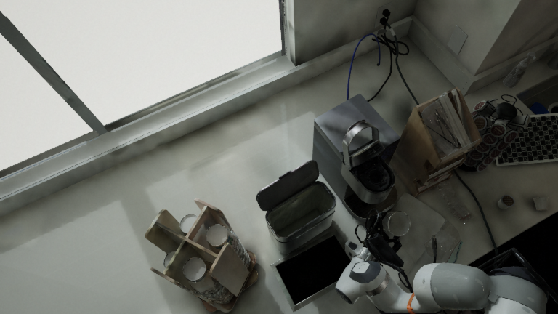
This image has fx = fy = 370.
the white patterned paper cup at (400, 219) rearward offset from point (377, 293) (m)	0.3
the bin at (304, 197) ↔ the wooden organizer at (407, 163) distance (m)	0.4
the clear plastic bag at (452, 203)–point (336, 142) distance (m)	0.6
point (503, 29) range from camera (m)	1.4
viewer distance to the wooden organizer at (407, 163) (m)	1.4
